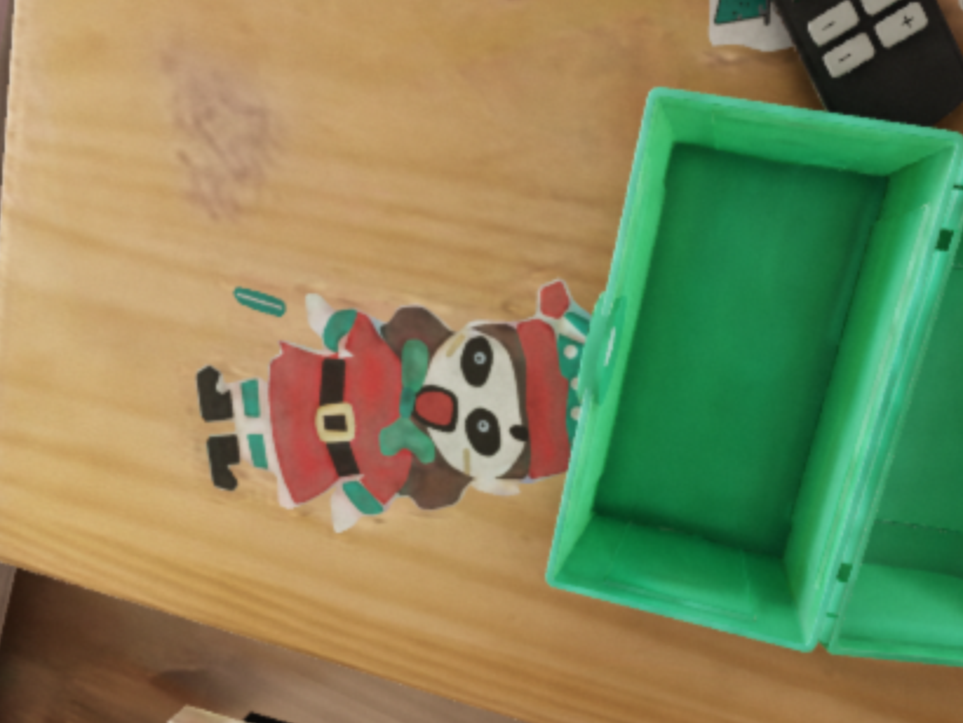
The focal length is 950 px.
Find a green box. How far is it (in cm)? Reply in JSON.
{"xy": [896, 301], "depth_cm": 24.4}
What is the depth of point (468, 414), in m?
0.333
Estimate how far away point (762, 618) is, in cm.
27.1
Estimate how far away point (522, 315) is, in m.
0.321
